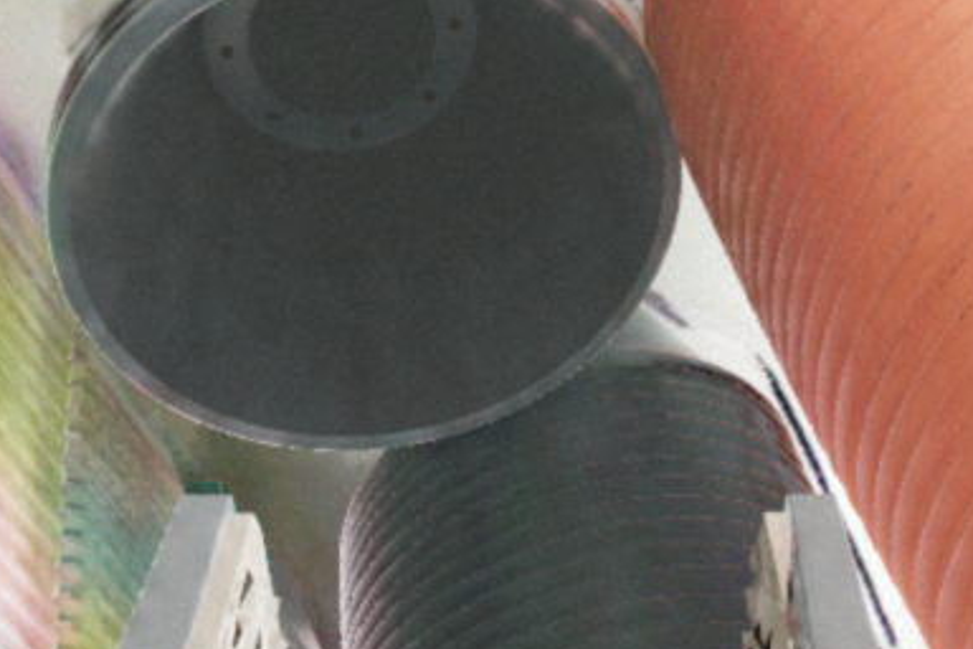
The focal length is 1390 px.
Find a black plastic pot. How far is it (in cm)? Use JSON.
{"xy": [287, 155], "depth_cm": 84.2}
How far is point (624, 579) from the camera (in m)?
0.663
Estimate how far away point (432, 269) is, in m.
0.813
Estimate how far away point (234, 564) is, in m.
0.111
